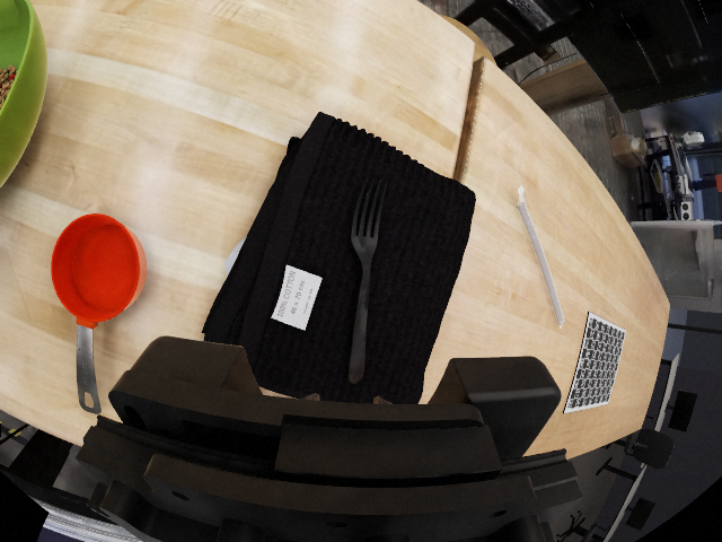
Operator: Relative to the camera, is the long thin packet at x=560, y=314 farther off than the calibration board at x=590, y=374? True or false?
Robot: False
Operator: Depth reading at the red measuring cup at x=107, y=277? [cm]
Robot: 18.6 centimeters
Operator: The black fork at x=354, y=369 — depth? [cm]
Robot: 23.9 centimeters
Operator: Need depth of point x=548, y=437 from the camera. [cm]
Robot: 45.5 centimeters
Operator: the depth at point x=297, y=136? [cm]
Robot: 25.2 centimeters
